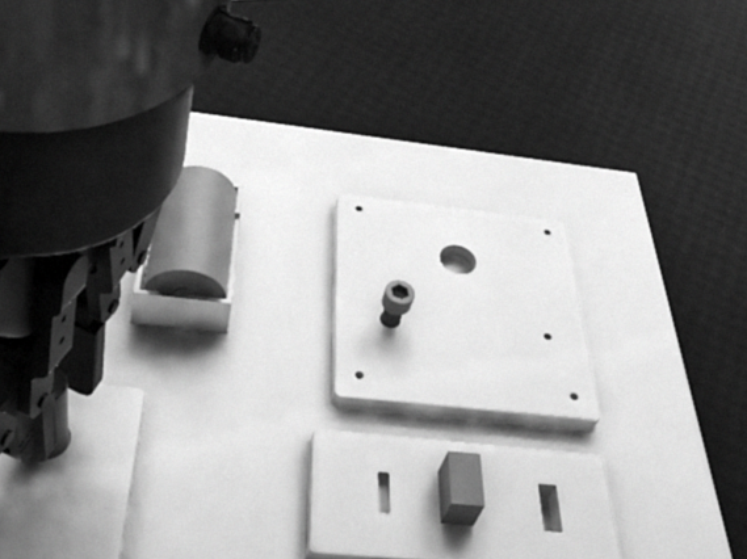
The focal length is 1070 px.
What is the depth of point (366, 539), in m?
0.381
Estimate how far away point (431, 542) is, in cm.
38.6
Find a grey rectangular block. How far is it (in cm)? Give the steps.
Pixel: (468, 505)
Edges: (459, 451), (463, 524)
Apparent size = √((463 − 459)² + (524 − 451)²) = 73 px
Real size ≈ 2.6 cm
Distance from the camera = focal length × real size ÷ apparent size = 1070 × 2.6 ÷ 73 = 38.1 cm
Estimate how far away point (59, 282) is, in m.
0.275
